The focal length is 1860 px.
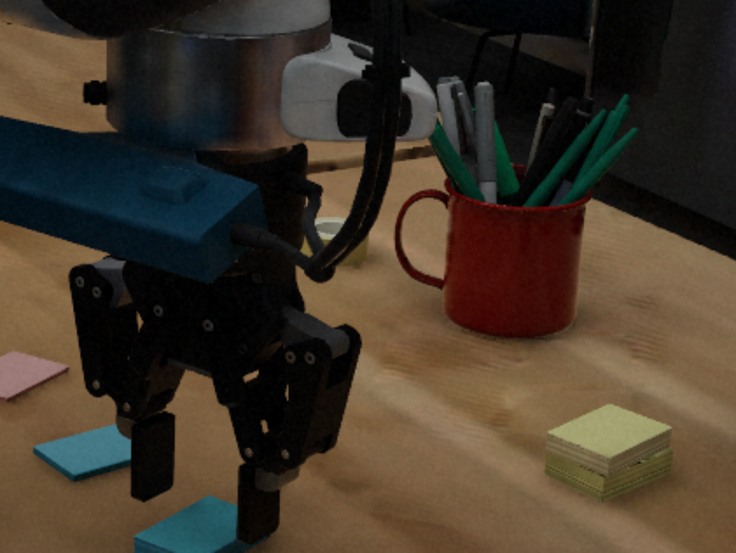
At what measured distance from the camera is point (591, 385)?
3.324ft

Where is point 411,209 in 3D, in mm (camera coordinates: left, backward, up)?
(-30, -1293, 47)

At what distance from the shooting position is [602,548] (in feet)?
2.749

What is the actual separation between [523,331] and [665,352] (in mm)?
82

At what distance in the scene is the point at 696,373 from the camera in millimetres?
1036

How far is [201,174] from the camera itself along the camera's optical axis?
67.4 centimetres

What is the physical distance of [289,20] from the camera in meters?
0.711

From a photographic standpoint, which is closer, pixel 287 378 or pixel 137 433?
pixel 287 378

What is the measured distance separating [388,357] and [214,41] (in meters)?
0.368

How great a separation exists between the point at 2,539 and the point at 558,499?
258 millimetres

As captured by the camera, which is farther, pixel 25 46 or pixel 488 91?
pixel 25 46

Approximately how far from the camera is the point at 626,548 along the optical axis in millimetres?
839

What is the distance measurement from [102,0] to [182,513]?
0.286 meters

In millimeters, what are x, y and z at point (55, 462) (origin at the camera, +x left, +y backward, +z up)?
(148, -888, -88)

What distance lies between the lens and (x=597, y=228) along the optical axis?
1.271 meters

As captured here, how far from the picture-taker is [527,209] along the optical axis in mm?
1038
